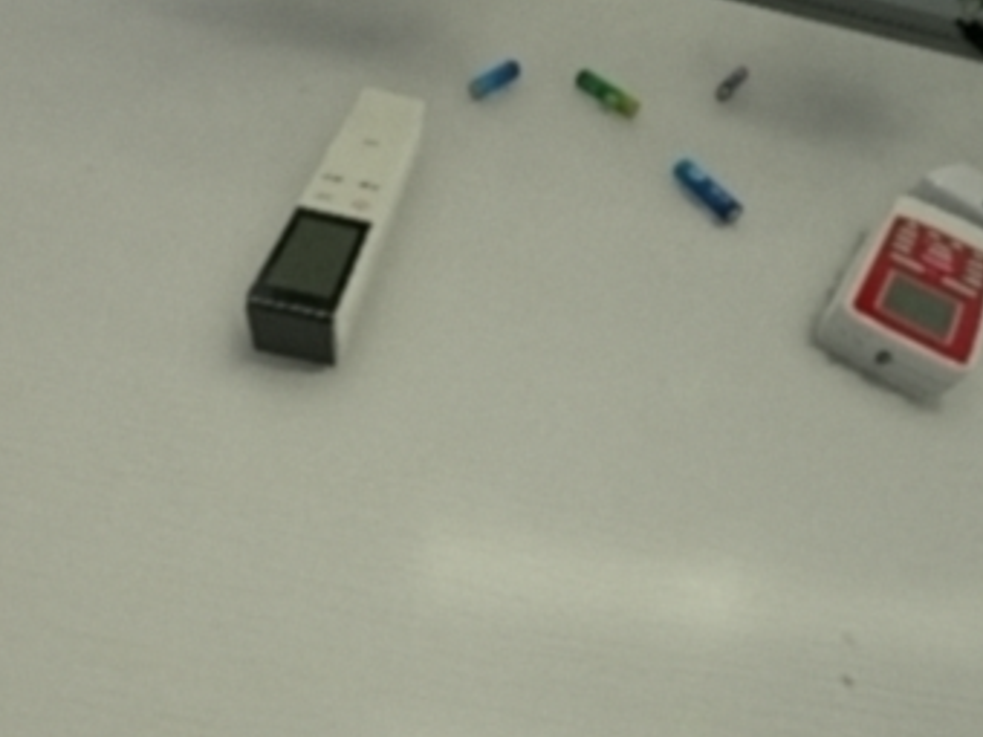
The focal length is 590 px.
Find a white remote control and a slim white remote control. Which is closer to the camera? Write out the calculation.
White remote control: at (932, 313), depth ~ 22.8 cm
Slim white remote control: at (296, 270), depth ~ 17.8 cm
Depths: 17.8 < 22.8
Closer to the camera: slim white remote control
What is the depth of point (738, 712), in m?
0.14
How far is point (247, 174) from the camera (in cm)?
24.3
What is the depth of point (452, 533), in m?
0.16
